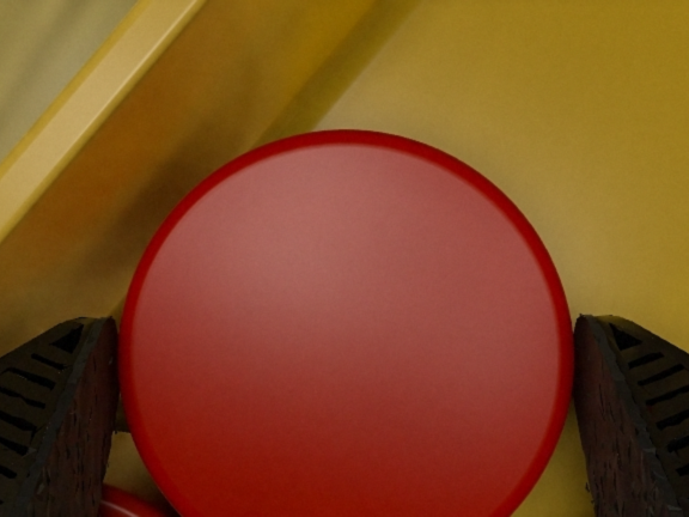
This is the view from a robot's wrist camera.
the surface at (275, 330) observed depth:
0.125m
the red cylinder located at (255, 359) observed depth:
0.125m
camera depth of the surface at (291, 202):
0.125m
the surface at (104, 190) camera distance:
0.118m
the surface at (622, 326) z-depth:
0.121m
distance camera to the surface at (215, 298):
0.125m
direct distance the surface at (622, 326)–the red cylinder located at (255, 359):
0.042m
